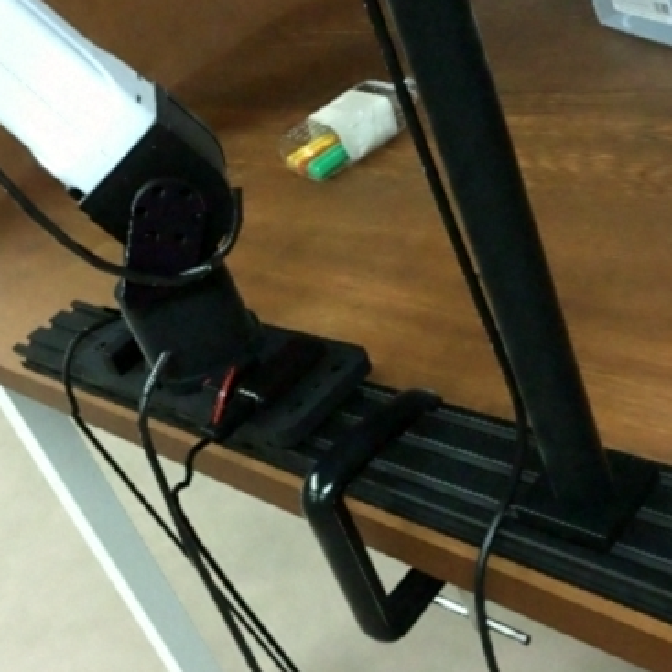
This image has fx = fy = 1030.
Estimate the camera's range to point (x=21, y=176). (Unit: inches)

42.3 inches

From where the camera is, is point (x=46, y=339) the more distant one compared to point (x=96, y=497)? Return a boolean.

false

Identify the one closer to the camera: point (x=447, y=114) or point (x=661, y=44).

point (x=447, y=114)

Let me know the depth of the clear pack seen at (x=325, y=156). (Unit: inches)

31.9 inches

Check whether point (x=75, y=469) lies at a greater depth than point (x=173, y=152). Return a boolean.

true

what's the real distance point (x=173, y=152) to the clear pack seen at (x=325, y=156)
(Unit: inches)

13.0 inches

